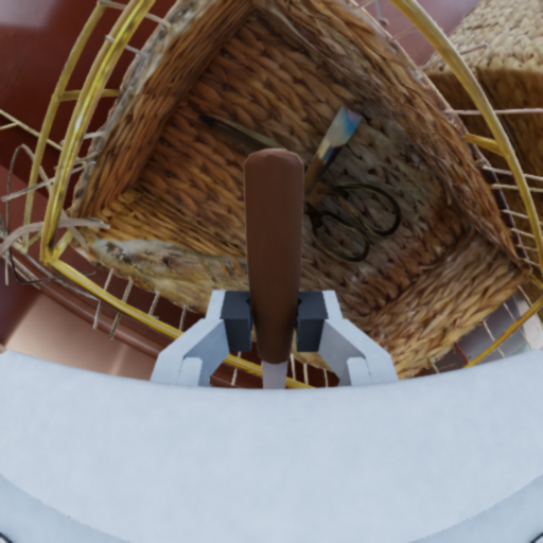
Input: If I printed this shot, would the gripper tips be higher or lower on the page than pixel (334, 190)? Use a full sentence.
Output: In the shot, the gripper tips appear lower than pixel (334, 190).
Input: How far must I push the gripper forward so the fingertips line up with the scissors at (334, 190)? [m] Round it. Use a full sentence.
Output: Looking down the gripper's axis, the fingertips are behind the scissors at (334, 190) by 0.19 m.
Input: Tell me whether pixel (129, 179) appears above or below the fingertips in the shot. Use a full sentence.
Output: In the shot, pixel (129, 179) is above the fingertips.
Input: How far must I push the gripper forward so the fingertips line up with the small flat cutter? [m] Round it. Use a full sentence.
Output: Looking down the gripper's axis, the fingertips are behind the small flat cutter by 0.19 m.
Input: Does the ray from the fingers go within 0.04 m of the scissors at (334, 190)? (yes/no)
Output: no
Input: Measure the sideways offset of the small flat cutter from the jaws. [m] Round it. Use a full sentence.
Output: The lateral move that lines the hand up with the small flat cutter is 0.05 m to the right.
